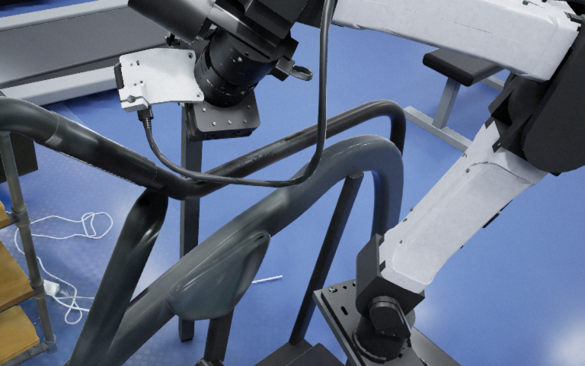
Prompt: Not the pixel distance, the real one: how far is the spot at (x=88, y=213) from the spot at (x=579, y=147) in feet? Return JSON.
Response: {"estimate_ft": 7.0}

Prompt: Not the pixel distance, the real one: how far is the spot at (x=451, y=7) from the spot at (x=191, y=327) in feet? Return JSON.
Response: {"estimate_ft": 5.3}

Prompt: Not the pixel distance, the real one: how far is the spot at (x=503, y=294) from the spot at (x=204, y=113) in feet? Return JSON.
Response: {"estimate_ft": 6.7}

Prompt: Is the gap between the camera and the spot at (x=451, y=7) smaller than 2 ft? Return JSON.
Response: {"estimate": true}

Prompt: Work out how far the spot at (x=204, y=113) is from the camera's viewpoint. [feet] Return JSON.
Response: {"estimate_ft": 1.7}

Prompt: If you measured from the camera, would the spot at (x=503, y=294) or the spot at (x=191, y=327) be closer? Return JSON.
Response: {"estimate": "spot at (x=191, y=327)"}

